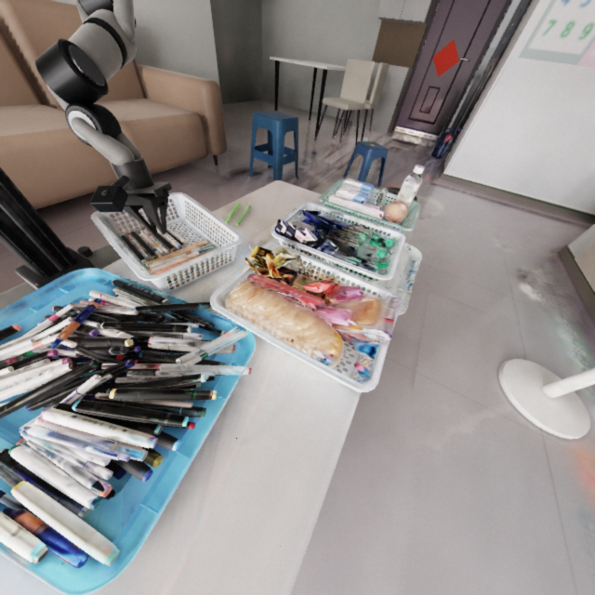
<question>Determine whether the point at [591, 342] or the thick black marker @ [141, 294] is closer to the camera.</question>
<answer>the thick black marker @ [141, 294]</answer>
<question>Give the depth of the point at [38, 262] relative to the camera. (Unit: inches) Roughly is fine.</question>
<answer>around 26 inches</answer>
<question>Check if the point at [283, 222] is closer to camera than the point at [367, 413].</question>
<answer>yes</answer>
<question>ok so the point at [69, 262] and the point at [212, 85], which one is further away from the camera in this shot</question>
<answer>the point at [212, 85]</answer>
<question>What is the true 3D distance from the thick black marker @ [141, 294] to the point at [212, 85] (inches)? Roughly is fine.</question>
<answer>around 82 inches</answer>
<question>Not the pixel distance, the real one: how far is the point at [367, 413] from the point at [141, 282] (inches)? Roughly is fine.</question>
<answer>around 32 inches</answer>
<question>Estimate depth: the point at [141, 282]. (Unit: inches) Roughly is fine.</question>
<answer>around 21 inches</answer>
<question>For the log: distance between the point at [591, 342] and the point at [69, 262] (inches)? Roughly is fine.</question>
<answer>around 93 inches</answer>
